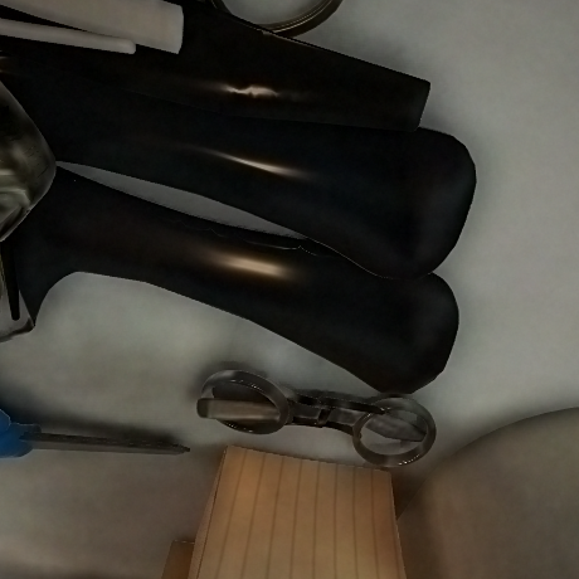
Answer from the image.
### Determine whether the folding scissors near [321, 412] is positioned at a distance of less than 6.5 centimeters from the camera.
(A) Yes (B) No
B

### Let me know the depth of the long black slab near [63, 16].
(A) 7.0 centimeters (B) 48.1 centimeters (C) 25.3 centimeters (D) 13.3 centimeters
A

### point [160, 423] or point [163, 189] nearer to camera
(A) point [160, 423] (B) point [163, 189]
B

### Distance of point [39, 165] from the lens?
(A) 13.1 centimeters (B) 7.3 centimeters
B

